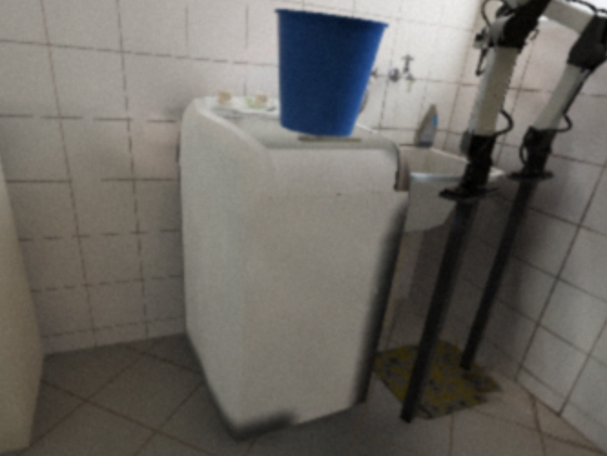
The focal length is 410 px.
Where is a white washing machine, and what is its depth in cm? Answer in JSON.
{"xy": [321, 221], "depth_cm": 106.5}
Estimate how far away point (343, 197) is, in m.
1.06
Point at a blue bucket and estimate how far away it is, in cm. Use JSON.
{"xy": [314, 61], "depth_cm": 97.6}
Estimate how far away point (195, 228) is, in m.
1.32
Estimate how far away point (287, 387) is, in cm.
128.6
